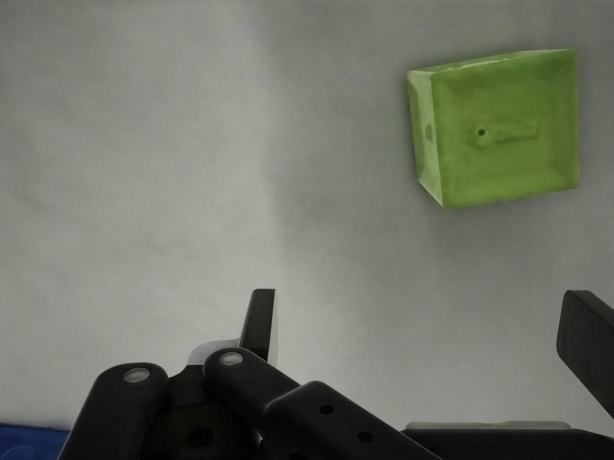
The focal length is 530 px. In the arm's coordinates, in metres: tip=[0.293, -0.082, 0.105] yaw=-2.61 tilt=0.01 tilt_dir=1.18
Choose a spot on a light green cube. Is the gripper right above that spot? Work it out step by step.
Light green cube: pixel (470, 123)
Spot straight below the gripper: (372, 211)
Gap right in the image ~ 0.031 m
Gap up in the image ~ 0.050 m
Image right, in the arm's axes = (cos(yaw), sin(yaw)) = (cos(-2.61), sin(-2.61)) = (-0.862, -0.507)
Image up, in the arm's axes = (-sin(yaw), cos(yaw)) = (0.507, -0.862)
Move = gap right * image right + gap up * image up = 0.031 * (-0.862, -0.507) + 0.050 * (0.507, -0.862) = (-0.001, -0.059) m
Target = tip + move = (0.293, -0.082) + (-0.001, -0.059) = (0.292, -0.141) m
Distance to move = sqrt((-0.001)**2 + (-0.059)**2) = 0.059 m
Lined up (within 0.02 m)? 0.059 >= 0.02, so no
